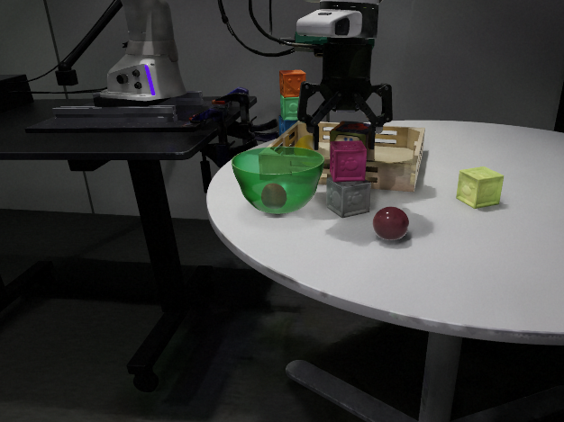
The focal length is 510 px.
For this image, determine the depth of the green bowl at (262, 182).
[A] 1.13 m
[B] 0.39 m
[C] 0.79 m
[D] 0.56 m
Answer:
C
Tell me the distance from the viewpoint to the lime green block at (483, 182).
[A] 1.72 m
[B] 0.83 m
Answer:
B
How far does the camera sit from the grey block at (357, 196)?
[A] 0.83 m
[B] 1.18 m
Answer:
A
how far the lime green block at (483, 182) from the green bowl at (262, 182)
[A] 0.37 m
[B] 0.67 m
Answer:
A
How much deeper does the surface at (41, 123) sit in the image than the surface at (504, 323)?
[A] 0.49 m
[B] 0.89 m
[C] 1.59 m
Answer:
B
